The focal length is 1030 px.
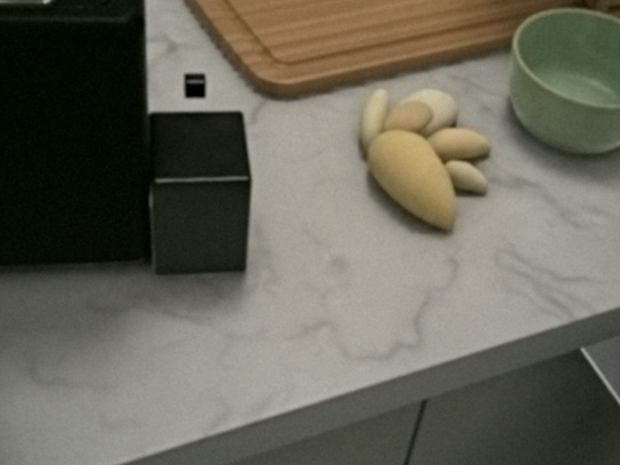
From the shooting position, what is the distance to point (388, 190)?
0.68 meters

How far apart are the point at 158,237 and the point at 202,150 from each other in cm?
5.7

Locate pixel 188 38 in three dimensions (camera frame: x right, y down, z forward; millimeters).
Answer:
(-93, -148, 794)

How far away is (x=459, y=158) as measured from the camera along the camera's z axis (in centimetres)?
71.6

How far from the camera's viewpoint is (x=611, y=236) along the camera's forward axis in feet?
2.25

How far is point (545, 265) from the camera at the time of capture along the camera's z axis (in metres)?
0.66

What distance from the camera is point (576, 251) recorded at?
675 millimetres

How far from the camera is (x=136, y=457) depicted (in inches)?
21.45

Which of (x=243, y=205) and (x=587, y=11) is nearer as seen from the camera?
(x=243, y=205)

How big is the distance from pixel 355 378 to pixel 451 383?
0.233ft

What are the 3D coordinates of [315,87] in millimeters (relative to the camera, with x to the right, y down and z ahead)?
(4, -106, 759)

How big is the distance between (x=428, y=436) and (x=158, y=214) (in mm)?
256

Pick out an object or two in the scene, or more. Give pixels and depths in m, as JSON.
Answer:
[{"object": "black box", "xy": [212, 217], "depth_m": 0.596}, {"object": "beige toy food", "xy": [425, 136], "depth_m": 0.714}, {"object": "green bowl", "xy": [596, 87], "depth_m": 0.788}]

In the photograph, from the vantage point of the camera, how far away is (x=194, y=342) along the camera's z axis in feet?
1.96

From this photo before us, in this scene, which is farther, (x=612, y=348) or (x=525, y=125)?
(x=525, y=125)

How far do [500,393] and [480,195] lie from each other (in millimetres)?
137

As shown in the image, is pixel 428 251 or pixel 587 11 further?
pixel 587 11

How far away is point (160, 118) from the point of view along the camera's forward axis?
608 millimetres
